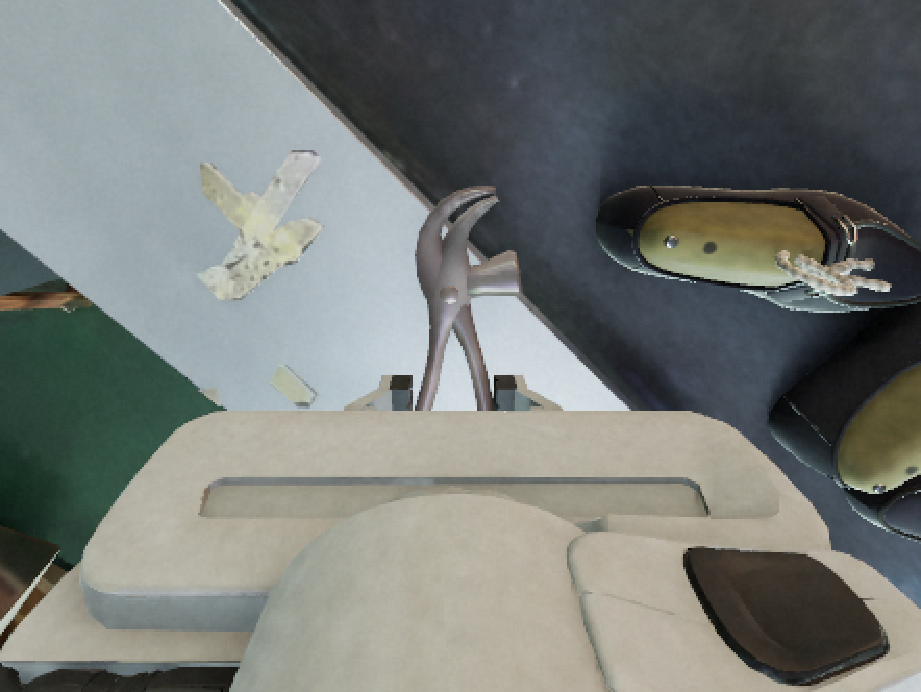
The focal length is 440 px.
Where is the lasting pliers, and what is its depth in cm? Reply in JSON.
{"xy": [449, 280], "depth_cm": 19.2}
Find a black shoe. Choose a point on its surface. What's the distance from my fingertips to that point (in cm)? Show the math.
Where the fingertips would meet: pixel (453, 388), depth ≈ 21.9 cm
Black shoe: pixel (767, 251), depth ≈ 24.9 cm
Forward = object depth - fingertip depth = 24.9 - 21.9 = 3.0 cm
Right of the fingertips ≈ 18.0 cm
Down from the fingertips ≈ -7.0 cm
Distance = √(forward² + right² + down²) = √(3.0² + 18.0² + (-7.0)²) = 19.5 cm
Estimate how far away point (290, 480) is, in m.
0.131
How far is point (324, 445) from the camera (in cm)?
14.5
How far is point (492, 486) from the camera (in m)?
0.130
